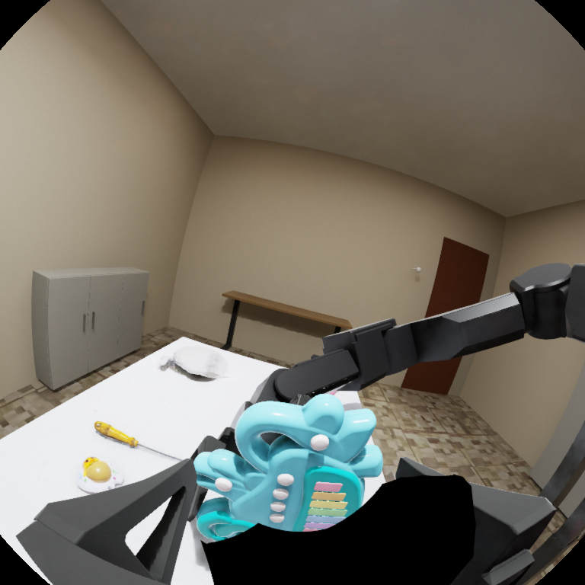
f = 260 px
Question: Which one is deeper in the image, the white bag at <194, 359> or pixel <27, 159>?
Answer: pixel <27, 159>

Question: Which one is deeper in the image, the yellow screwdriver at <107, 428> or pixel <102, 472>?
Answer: the yellow screwdriver at <107, 428>

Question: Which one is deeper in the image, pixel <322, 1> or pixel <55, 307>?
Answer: pixel <55, 307>

